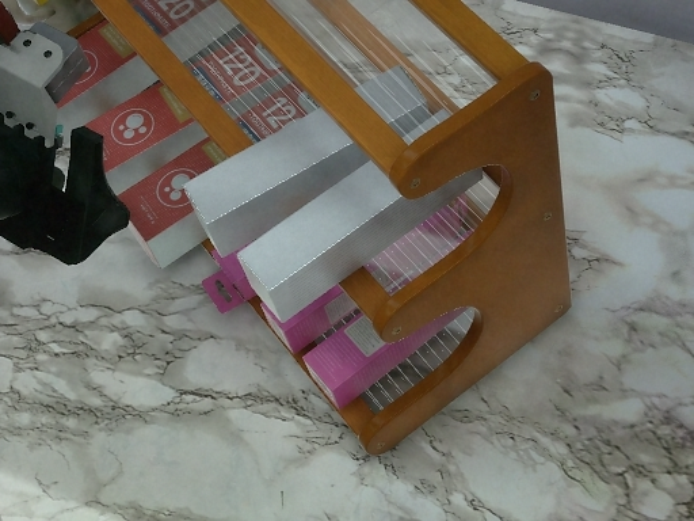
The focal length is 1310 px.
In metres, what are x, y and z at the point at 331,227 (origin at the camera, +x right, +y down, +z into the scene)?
(-0.010, -0.021, 0.831)

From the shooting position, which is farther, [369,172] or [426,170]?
[369,172]

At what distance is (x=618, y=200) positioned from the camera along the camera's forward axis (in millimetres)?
1037

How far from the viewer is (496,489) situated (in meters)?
0.940

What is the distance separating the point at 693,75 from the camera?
42.55 inches

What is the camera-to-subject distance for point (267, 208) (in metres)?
0.868

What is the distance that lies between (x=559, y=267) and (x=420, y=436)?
163 mm

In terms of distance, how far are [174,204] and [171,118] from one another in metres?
0.085

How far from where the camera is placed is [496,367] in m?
0.984

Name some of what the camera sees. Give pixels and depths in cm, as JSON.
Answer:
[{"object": "silver toothpaste box", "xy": [285, 261], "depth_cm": 82.4}]

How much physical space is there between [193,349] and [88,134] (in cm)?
21.9

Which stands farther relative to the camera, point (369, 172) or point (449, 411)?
point (449, 411)

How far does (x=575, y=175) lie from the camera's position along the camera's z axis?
105.5 centimetres

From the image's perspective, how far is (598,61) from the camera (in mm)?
1105

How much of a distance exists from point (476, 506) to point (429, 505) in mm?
34

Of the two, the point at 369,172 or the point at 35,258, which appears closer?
the point at 369,172

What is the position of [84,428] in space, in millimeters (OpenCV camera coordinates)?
(-206, 131, 1026)

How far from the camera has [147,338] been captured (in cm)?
105.5
